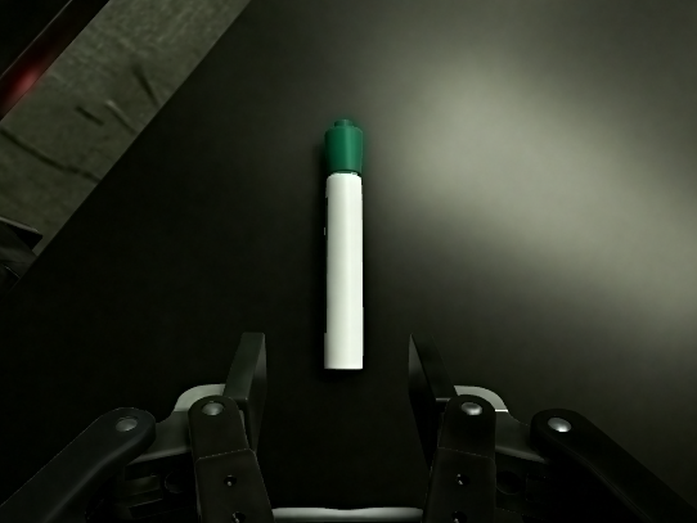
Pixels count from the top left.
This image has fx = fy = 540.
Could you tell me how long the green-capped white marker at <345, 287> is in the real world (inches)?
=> 3.6
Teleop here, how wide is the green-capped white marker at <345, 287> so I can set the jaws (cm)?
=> 1.7
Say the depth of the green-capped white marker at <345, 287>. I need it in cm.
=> 24.5
